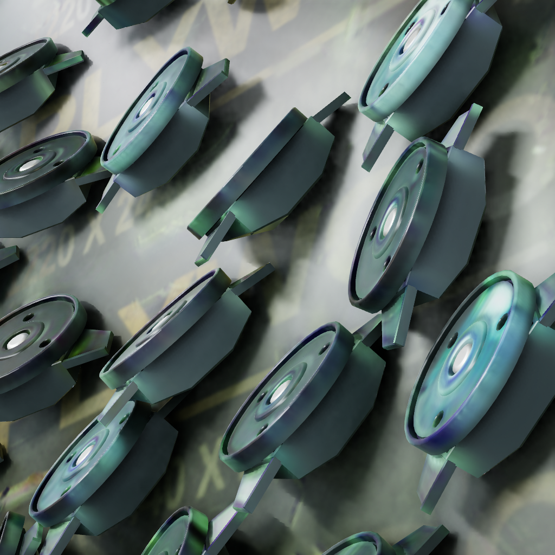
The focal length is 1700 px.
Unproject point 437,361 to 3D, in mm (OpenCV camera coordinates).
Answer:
(36, 19, 386)

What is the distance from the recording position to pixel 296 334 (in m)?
0.441

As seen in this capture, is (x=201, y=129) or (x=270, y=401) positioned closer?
(x=270, y=401)

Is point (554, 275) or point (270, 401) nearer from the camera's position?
point (554, 275)

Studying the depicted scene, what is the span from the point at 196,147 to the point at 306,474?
0.430 feet

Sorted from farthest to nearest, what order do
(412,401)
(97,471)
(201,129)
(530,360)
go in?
1. (201,129)
2. (97,471)
3. (412,401)
4. (530,360)

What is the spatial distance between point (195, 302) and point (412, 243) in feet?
0.254

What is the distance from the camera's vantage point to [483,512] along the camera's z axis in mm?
373

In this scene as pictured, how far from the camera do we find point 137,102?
523 millimetres

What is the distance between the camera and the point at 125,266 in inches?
20.12

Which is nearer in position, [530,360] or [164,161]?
[530,360]

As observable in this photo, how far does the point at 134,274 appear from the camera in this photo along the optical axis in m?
0.506

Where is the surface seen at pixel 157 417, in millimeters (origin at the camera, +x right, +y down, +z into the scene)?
(-32, 37, 454)

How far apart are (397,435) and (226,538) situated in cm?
4.8

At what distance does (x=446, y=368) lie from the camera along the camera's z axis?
1.231 feet

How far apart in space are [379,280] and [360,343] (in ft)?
0.068

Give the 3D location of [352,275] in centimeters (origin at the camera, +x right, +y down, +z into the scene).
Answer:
(1.8, -0.1, 41.8)

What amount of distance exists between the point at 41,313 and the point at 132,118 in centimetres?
6.6

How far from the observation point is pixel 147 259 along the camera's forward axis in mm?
504

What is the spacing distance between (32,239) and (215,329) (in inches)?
5.18

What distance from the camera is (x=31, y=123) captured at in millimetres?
586

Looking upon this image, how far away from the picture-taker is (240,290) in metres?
0.447

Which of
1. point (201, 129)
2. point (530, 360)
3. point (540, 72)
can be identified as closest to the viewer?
point (530, 360)
